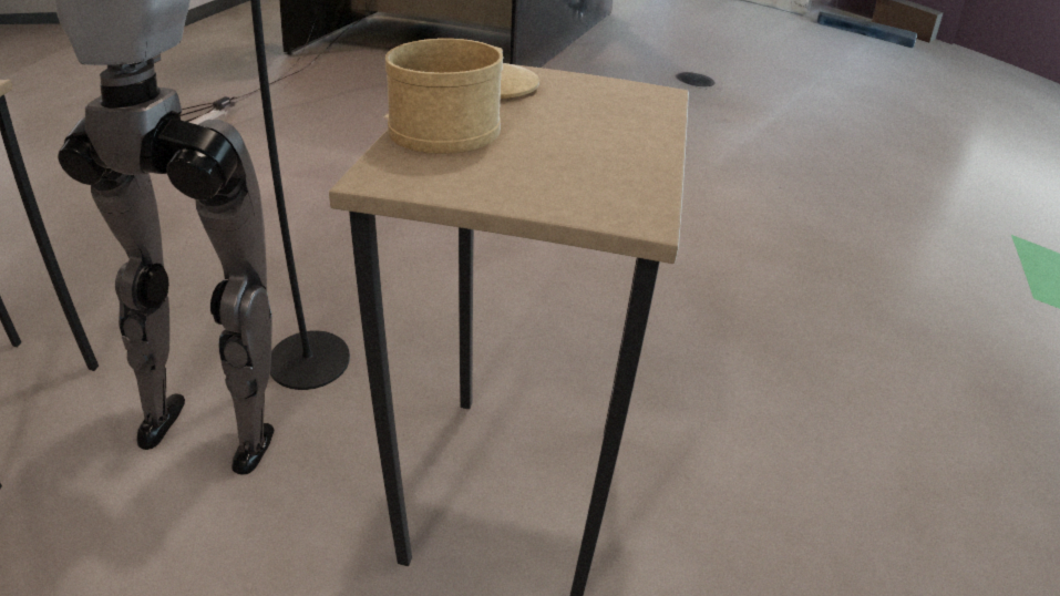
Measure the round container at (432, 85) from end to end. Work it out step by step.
Real size ≈ 12.4 cm
Edges: (387, 96), (499, 96)
Apparent size = 499 − 387 = 112 px
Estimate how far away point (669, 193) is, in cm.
71.1
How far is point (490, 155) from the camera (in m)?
0.753
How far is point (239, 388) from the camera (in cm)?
121.8
